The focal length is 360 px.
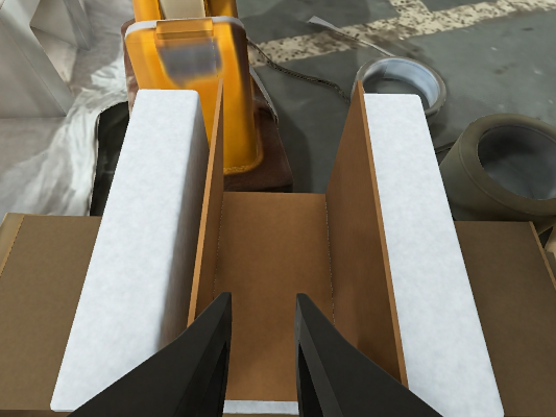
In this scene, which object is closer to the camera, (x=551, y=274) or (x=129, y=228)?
(x=129, y=228)

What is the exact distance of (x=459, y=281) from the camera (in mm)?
119

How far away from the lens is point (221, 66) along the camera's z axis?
194 millimetres

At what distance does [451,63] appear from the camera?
0.420 metres

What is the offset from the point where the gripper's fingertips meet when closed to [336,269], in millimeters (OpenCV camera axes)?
(37, 2, 88)

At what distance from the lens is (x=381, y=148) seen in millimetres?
146

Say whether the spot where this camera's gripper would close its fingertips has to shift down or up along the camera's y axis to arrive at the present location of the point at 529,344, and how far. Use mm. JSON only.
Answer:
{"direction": "down", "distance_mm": 54}

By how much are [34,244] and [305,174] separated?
0.734ft

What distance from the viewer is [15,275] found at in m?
0.241

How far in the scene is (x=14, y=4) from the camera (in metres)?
0.265

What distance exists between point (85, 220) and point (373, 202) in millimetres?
221

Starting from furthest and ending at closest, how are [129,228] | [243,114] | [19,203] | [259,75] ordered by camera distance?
[259,75], [19,203], [243,114], [129,228]

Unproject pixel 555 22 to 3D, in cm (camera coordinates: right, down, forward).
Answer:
(35.1, -23.6, 46.4)

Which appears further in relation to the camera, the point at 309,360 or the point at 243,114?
the point at 243,114

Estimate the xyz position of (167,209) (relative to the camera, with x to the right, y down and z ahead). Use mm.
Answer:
(-40, 0, 129)

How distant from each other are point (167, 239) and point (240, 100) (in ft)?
0.391

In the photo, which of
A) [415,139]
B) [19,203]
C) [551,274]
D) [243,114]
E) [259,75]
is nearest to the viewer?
[415,139]

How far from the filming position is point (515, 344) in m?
0.229

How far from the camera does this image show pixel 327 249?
22.7cm

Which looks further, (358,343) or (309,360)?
(358,343)

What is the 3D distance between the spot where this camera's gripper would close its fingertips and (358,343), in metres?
0.058

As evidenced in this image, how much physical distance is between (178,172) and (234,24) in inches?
3.95

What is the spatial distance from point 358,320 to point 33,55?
1.047 ft

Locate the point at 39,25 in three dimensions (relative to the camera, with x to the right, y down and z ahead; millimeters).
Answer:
(-243, -186, 359)

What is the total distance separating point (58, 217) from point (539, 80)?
0.501 m

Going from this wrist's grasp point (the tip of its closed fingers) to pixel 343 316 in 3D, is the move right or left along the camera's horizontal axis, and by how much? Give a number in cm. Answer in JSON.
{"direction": "right", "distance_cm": 3.7}

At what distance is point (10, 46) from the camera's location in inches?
10.55
